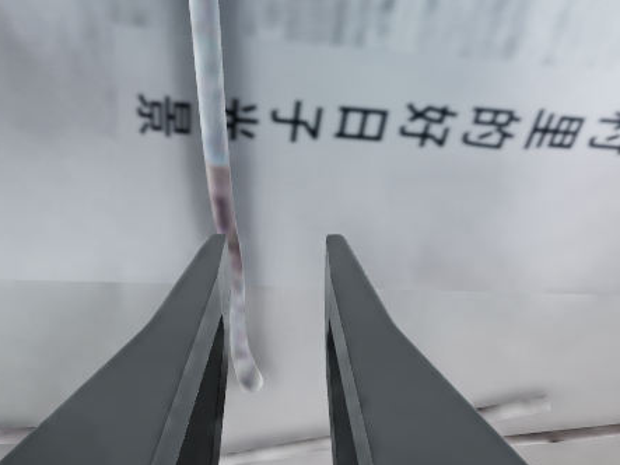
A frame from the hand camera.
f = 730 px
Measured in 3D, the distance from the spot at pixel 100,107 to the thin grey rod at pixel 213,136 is 24 mm.
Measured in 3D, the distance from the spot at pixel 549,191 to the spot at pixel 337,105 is 54 mm.
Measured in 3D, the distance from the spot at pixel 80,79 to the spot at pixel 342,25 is 52 mm.
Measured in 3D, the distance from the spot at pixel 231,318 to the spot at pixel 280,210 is 35 mm.
